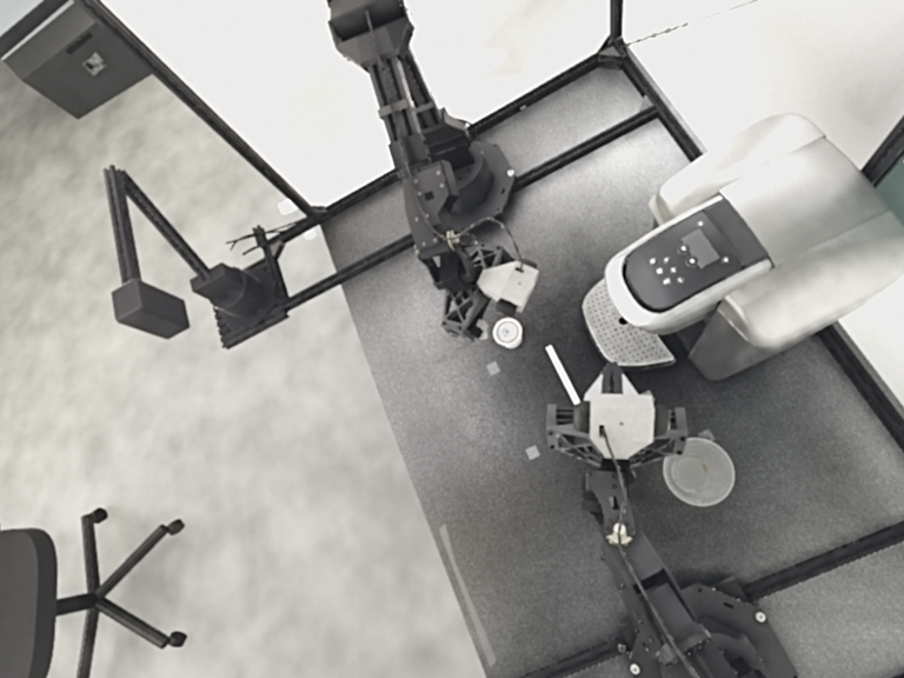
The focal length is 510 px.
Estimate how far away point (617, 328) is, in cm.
88.2
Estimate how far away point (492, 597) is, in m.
0.844
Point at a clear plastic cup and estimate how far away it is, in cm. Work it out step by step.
Position in the image: (683, 474)
Edges: (675, 494), (726, 452)
Size in the image = √((726 − 675)² + (494 − 452)²) = 66 px
Real size ≈ 9.7 cm
Distance = focal length × real size / size in the image = 510 × 9.7 / 66 = 75.0 cm
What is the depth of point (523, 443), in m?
0.901
